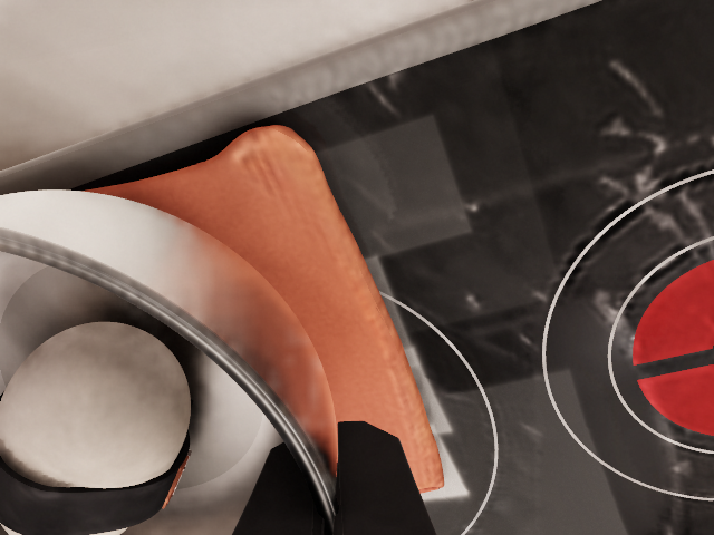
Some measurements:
| viewer distance to the surface at 376,293 | 6.7 in. |
| range to the surface at 206,115 | 6.3 in. |
| the surface at 360,508 z distance from camera | 4.6 in. |
| lens-to-surface at 517,477 distance | 7.7 in. |
